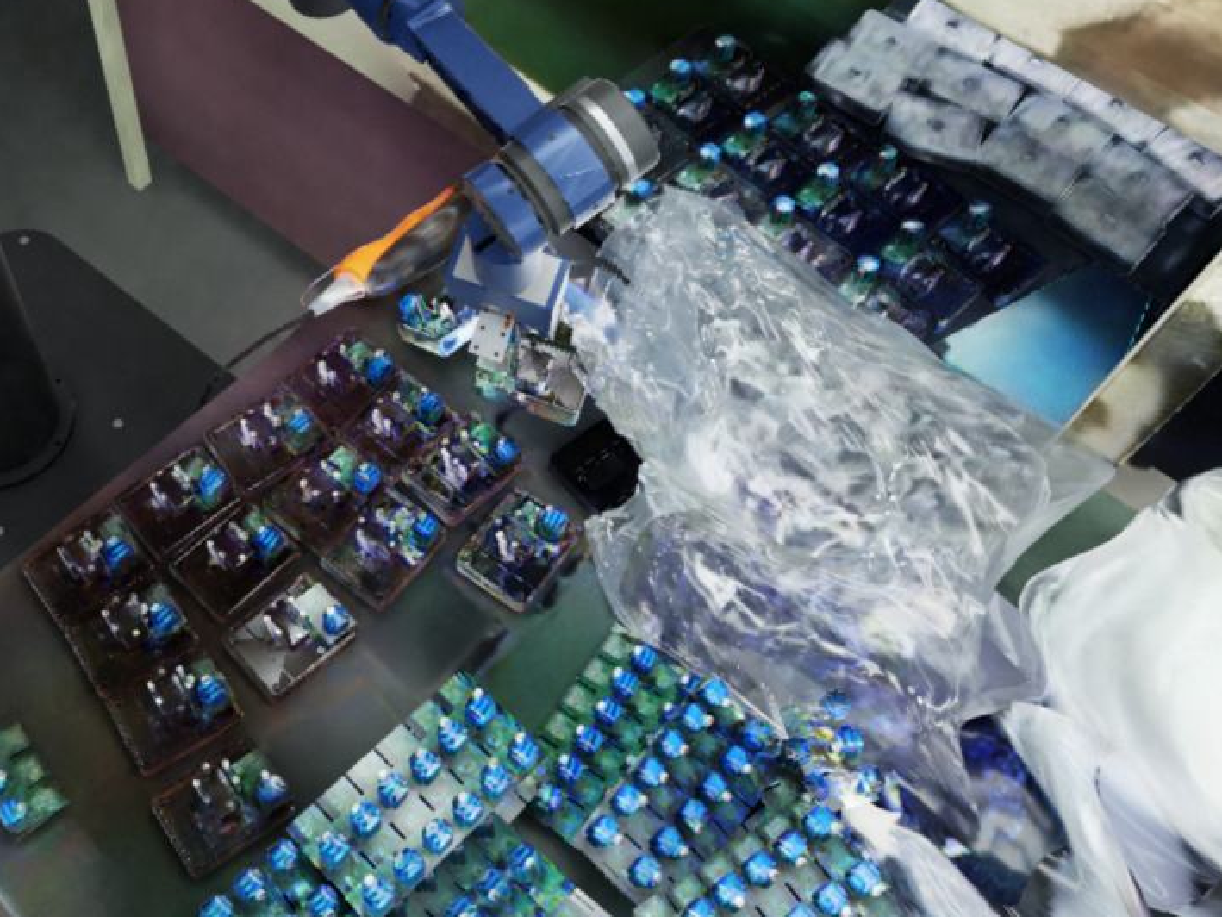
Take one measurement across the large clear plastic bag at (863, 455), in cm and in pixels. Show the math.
Real size: about 43.0 cm
Edges: (594, 273), (1016, 560)
Size in pixels = sqrt((1016 - 594)^2 + (560 - 273)^2) = 510 px
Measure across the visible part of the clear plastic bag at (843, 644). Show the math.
Real size: about 35.6 cm
Edges: (584, 526), (992, 712)
Size in pixels = sqrt((992 - 584)^2 + (712 - 526)^2) = 448 px
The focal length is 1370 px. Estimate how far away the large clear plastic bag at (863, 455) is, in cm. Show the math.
Depth = focal length * real size / size in pixels = 1370 * 43.0 / 510 = 115.5 cm
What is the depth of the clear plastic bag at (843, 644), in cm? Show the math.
Depth = focal length * real size / size in pixels = 1370 * 35.6 / 448 = 108.9 cm
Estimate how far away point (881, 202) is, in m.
1.392
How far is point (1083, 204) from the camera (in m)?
1.397
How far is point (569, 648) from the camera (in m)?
1.180
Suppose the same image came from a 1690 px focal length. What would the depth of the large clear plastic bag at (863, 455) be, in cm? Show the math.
Depth = focal length * real size / size in pixels = 1690 * 43.0 / 510 = 142.5 cm
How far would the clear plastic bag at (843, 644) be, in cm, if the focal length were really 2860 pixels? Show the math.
Depth = focal length * real size / size in pixels = 2860 * 35.6 / 448 = 227.3 cm
